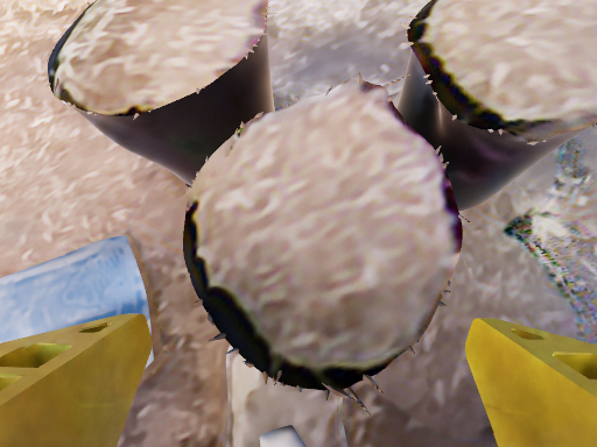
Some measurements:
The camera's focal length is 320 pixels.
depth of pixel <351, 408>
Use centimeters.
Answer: The z-distance from the camera to pixel <351, 408> is 18.6 cm.
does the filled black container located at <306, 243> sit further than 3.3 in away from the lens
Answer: Yes
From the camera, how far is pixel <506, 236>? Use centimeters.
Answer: Pixel <506, 236> appears at a camera distance of 22.0 cm.
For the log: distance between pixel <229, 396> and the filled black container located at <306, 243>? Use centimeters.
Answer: The segment joining pixel <229, 396> and the filled black container located at <306, 243> has a length of 13.5 cm.
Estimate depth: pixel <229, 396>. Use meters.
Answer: Measured from the camera, pixel <229, 396> is 0.189 m away.
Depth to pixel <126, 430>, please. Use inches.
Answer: The estimated depth of pixel <126, 430> from the camera is 7.4 in.
